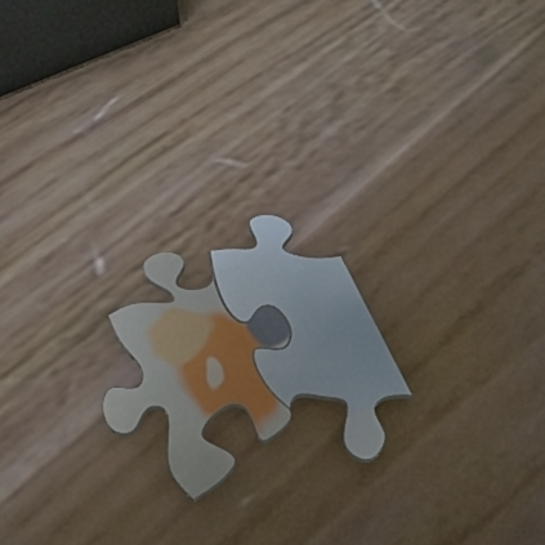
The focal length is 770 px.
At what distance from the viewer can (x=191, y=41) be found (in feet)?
0.68

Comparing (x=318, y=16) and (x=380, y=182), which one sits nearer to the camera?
(x=380, y=182)

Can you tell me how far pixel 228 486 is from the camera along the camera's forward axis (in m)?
0.15

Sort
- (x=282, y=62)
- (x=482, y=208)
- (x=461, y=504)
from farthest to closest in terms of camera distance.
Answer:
(x=282, y=62) > (x=482, y=208) > (x=461, y=504)

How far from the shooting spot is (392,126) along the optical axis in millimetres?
192

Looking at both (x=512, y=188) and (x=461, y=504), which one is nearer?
(x=461, y=504)

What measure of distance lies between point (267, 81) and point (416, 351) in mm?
83

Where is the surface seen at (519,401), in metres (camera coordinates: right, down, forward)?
(0.050, 0.026, 0.156)

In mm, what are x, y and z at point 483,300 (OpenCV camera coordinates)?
(46, 6, 168)

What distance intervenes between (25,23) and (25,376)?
0.09 meters

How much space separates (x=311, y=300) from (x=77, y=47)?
92 mm

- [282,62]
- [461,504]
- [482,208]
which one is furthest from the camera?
[282,62]

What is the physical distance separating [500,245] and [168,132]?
8.5cm

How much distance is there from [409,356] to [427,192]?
0.142ft

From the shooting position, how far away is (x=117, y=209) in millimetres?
178

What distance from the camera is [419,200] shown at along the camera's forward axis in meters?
0.18

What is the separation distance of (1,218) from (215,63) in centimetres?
6.9

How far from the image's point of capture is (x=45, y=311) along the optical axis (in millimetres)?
164

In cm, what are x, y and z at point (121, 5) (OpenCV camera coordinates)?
(-3.9, -6.8, 19.2)

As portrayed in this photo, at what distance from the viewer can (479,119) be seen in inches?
7.65

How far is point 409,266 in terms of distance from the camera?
17.2 centimetres

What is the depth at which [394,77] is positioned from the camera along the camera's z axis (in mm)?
201

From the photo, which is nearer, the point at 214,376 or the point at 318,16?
the point at 214,376
